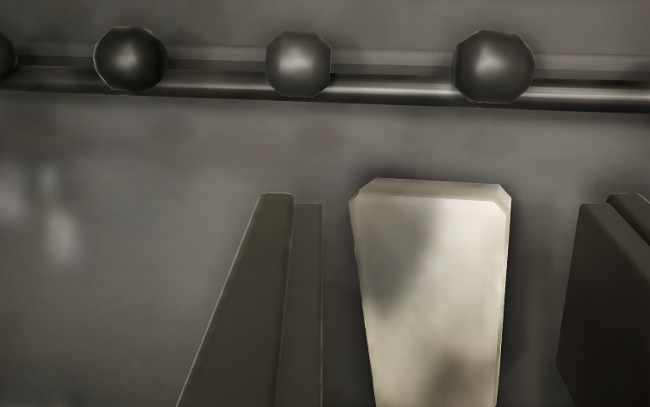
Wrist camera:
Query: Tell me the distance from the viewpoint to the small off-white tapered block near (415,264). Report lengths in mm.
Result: 97 millimeters
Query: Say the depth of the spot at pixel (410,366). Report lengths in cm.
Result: 10 centimeters
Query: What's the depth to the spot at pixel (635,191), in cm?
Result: 10 centimeters
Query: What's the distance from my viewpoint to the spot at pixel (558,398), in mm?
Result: 109 millimeters
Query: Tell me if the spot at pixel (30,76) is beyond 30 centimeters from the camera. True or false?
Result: false
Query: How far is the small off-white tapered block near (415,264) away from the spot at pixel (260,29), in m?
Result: 0.05 meters
